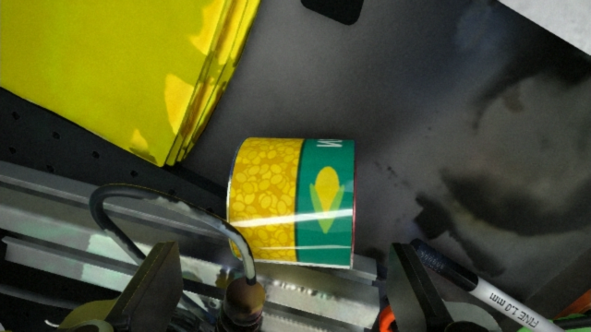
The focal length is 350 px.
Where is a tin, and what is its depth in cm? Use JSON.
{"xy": [284, 219], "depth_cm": 15.1}
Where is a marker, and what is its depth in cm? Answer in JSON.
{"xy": [539, 324], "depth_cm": 22.0}
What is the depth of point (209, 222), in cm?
14.3
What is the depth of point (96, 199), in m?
0.13
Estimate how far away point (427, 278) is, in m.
0.10
